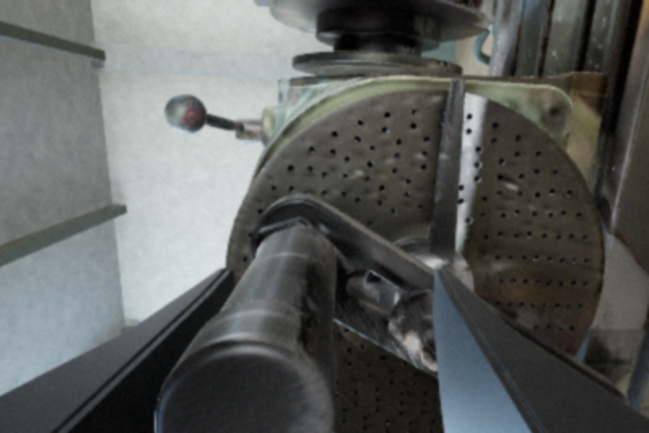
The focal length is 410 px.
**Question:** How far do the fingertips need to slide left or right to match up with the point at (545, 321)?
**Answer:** 8.1 cm right.

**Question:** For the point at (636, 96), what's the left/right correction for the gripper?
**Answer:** 14.2 cm right.

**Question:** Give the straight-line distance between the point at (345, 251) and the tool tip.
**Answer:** ~3.7 cm.

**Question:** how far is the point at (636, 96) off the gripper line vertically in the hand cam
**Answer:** 4.8 cm up.

